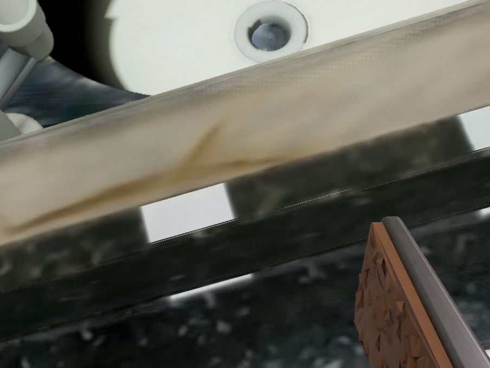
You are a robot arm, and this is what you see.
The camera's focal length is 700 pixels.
Q: Calculate the tool-frame translation, excluding approach, that aligns the gripper with the spot at pixel (x=349, y=287). (in cm)
A: 9.0 cm right, 12.4 cm down
Q: Which side of the fingers is the spot at pixel (x=465, y=270) on, and how far over in cm?
A: 14.4 cm right
Q: What is the lateral distance, with direction, from the gripper tips to the spot at pixel (x=336, y=178) in cm?
A: 6.8 cm right
